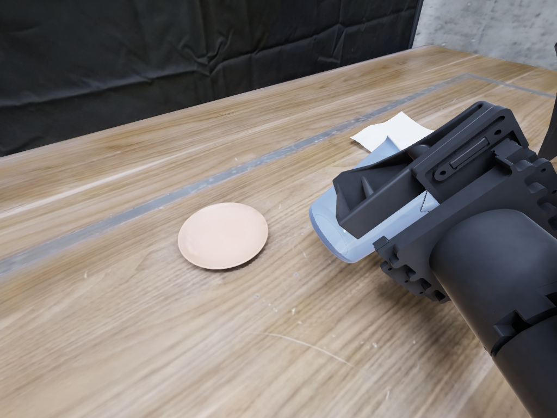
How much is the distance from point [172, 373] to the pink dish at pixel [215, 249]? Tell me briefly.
Just about 122 mm.
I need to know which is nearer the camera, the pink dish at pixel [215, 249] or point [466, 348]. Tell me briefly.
Point [466, 348] is closest.
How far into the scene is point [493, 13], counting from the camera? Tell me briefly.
About 830 mm from the camera.
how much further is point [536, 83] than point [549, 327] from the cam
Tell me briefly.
Depth difference is 596 mm.
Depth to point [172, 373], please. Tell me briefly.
It's about 222 mm away.
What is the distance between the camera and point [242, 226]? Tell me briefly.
About 334 mm from the camera.
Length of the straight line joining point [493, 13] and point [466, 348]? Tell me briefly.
Somewhere around 1027 mm.
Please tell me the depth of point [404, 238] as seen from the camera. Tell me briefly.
Close to 162 mm.
